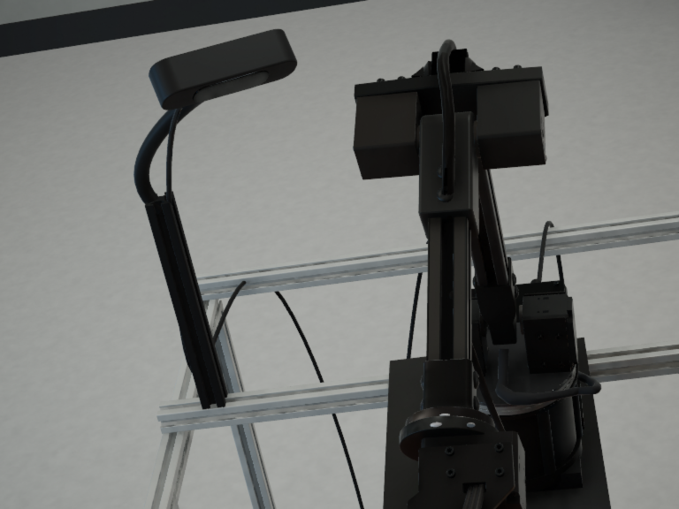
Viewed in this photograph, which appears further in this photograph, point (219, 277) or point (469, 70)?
point (219, 277)

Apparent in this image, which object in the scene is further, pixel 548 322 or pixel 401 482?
pixel 401 482

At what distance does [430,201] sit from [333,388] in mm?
495

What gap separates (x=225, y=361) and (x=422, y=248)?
235 millimetres

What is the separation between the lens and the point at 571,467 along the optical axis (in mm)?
1061

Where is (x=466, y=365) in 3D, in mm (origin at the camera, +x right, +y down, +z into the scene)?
(62, 54, 726)

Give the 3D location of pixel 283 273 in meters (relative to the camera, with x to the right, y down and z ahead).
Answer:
(-0.054, 0.018, 1.419)

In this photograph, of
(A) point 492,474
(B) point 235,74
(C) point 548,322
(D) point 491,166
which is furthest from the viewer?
(C) point 548,322

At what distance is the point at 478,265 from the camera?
963 millimetres

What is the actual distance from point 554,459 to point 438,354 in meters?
0.344

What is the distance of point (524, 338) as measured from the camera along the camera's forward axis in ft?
3.347

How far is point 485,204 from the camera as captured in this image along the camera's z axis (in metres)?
0.912

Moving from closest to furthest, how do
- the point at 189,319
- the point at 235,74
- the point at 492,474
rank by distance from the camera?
the point at 492,474, the point at 235,74, the point at 189,319

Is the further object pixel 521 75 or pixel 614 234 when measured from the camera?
pixel 614 234

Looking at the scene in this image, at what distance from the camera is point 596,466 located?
3.542 feet

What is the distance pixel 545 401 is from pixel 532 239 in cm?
41.2

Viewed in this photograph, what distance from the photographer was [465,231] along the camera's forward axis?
0.768 metres

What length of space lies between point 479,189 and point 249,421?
42.4 centimetres

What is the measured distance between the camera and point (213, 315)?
1.420 m

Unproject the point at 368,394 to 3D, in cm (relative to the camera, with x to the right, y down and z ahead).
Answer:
(2.4, 11.6, 122.8)

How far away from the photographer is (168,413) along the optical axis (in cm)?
125.1

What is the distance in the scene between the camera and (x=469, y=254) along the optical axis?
0.774 m

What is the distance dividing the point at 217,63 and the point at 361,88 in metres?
0.145
